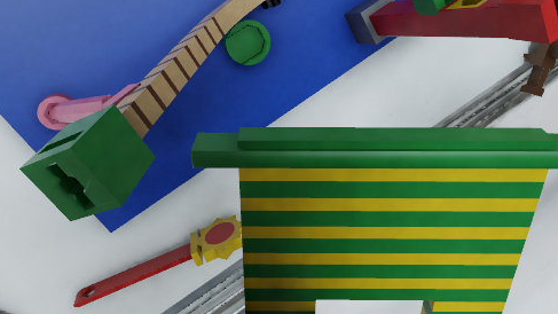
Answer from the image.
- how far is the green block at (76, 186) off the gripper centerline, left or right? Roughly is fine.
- Something like 7 centimetres left.
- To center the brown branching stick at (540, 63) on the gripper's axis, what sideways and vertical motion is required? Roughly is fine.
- To line the gripper up with the brown branching stick at (540, 63) in its own frame, it should move 24 centimetres right and 3 centimetres down.
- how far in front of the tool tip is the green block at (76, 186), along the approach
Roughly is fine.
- The green block at (76, 186) is 3 centimetres ahead.
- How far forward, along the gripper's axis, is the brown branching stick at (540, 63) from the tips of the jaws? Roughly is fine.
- It's 29 centimetres.
